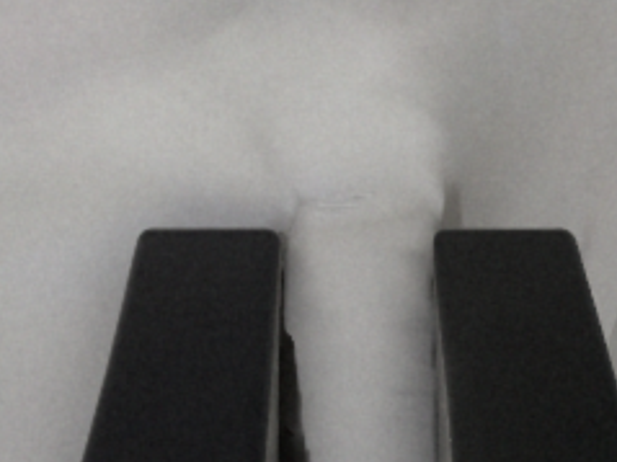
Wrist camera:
Please compute the straight-line distance between the spot at pixel (132,445) and the spot at pixel (569,282). Answer in centimeters.
approx. 2.3 centimetres

Compute the depth of the spot at pixel (569,282) in camera coordinates. Answer in centimeters.
approx. 7.2 centimetres

Estimate the distance from the camera to the spot at pixel (354,231). Answer in centimeters.
approx. 7.5 centimetres

Depth estimate for the spot at pixel (132,445), please. Answer in centimeters.
approx. 6.0 centimetres

